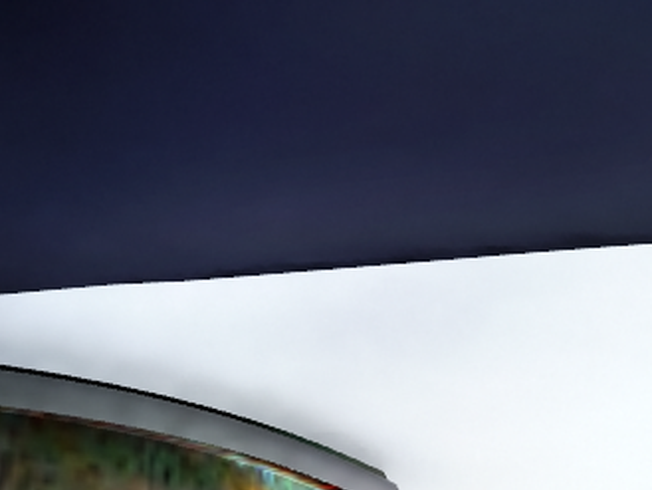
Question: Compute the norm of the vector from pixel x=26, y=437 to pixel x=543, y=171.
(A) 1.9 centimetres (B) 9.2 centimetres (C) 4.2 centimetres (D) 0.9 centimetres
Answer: (B)

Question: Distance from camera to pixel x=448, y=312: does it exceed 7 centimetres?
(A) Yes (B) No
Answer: (A)

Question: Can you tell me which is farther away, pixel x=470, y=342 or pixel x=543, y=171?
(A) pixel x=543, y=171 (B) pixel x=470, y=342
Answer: (B)

